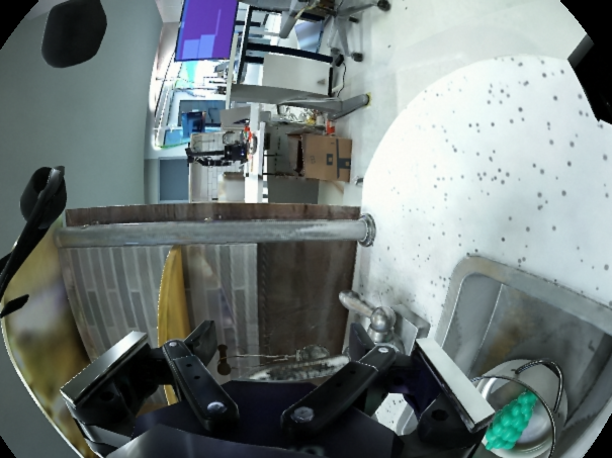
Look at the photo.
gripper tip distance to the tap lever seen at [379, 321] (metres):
0.102
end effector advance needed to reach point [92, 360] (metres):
0.074
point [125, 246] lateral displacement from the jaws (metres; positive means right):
-0.186
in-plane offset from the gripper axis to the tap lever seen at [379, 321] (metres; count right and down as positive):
[+0.086, +0.019]
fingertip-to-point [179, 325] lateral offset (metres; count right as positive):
-0.108
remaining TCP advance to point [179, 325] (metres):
0.054
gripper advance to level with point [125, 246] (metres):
0.075
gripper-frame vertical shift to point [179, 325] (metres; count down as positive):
+0.028
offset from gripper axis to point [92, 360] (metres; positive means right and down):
[-0.295, +0.122]
